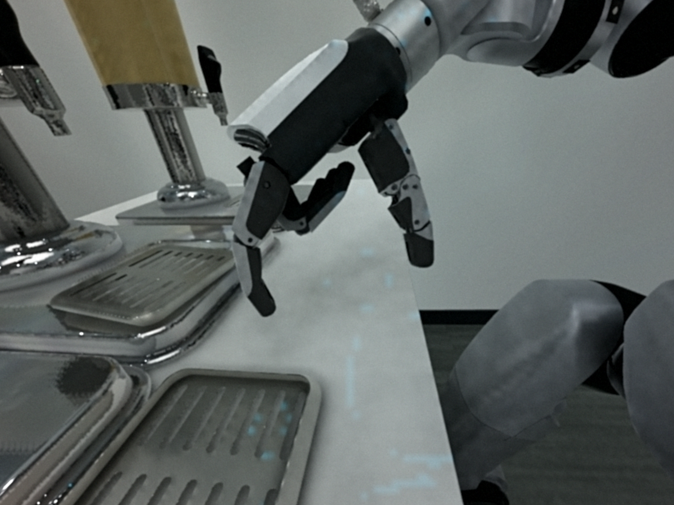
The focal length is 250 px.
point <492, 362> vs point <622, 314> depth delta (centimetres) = 6
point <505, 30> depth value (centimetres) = 19
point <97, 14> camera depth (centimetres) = 35
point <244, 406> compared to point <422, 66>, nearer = point <244, 406>
